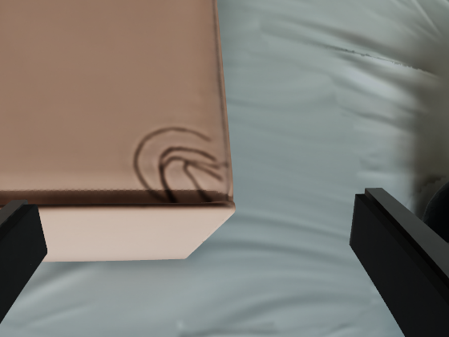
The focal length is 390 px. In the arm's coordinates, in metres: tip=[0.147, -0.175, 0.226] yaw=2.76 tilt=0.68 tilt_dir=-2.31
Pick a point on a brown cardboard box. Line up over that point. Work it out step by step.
Brown cardboard box: at (104, 107)
Where the gripper would land: (136, 274)
Gap right in the image ≈ -0.022 m
Gap up in the image ≈ 0.060 m
Image right, in the arm's axes = (cos(yaw), sin(yaw)) = (cos(2.76), sin(2.76)) = (-0.928, 0.372)
Image up, in the arm's axes = (-sin(yaw), cos(yaw)) = (-0.372, -0.928)
Move = gap right × image right + gap up × image up = -0.022 × (-0.928, 0.372) + 0.060 × (-0.372, -0.928) = (-0.002, -0.064) m
New position = tip + move = (0.147, -0.175) + (-0.002, -0.064) = (0.145, -0.239) m
Length of the move = √((-0.002)² + (-0.064)²) = 0.064 m
Lined up to begin with (within 0.02 m)? 0.064 ≥ 0.02, so no
